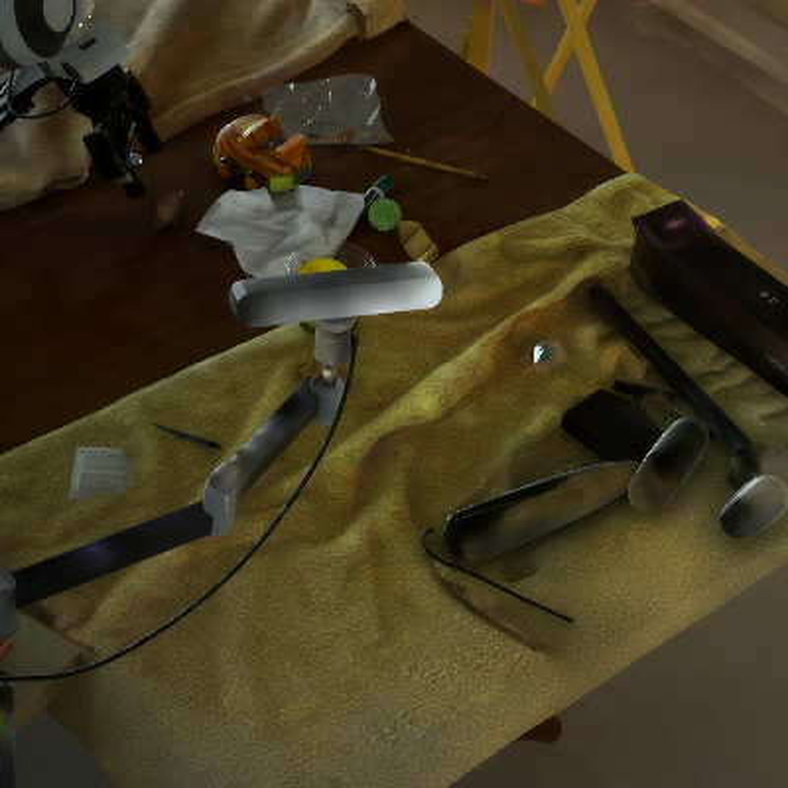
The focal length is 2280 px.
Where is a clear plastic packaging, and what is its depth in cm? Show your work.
Pixel: (337, 107)
Endpoints: (321, 79), (332, 145)
Size in the image = √((332 - 321)² + (145 - 79)²) = 67 px
Real size ≈ 8.6 cm
Distance = focal length · real size / size in the image = 2280 · 8.6 / 67 = 292.7 cm
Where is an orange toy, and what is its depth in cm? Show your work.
Pixel: (243, 136)
Endpoints: (212, 152), (309, 152)
Size in the image = 309 - 212 = 97 px
Real size ≈ 12.0 cm
Distance = focal length · real size / size in the image = 2280 · 12.0 / 97 = 282.1 cm
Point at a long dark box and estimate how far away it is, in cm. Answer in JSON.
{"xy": [759, 341], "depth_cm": 262.2}
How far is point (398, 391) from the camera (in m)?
2.547
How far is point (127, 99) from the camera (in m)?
2.668
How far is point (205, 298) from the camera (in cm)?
263.5
